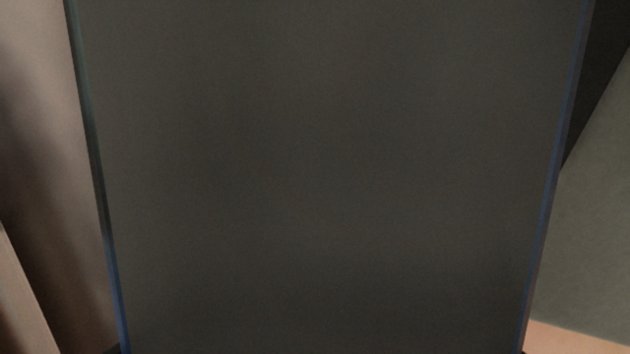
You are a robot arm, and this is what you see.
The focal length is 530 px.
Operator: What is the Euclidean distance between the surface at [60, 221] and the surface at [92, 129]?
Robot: 4.6 centimetres.
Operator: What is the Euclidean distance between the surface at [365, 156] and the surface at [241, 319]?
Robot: 3.8 centimetres.
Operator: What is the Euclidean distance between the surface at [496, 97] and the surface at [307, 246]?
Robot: 3.8 centimetres.
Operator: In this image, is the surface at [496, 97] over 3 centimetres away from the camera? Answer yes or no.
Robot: Yes.
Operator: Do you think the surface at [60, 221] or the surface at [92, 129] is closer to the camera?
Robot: The surface at [92, 129].
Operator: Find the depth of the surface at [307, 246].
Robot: 9.0 centimetres.
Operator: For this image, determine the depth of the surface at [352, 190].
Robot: 8.6 centimetres.
